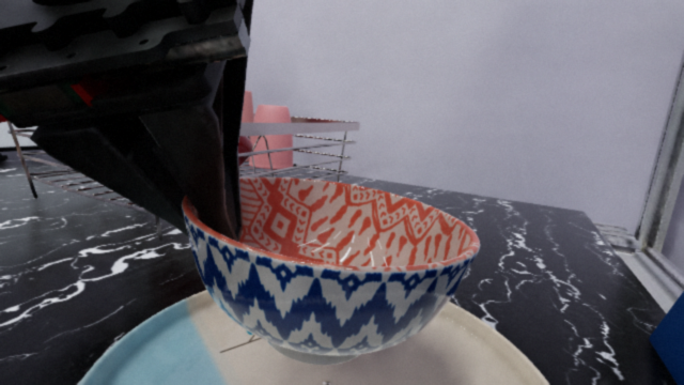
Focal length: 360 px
Any idea how far the metal wire dish rack @ (250, 127) is from the point at (350, 186)? A rough figure will do.
=> 21 centimetres
I want the depth gap: how far behind the point at (52, 113) is the metal wire dish rack @ (250, 127)? A rough figure will do.
=> 27 centimetres
Which one is closer up, the point at (244, 311) or the point at (537, 260)?
=> the point at (244, 311)
Measured from the camera, is the point at (350, 186) farther than the point at (84, 15)?
=> yes
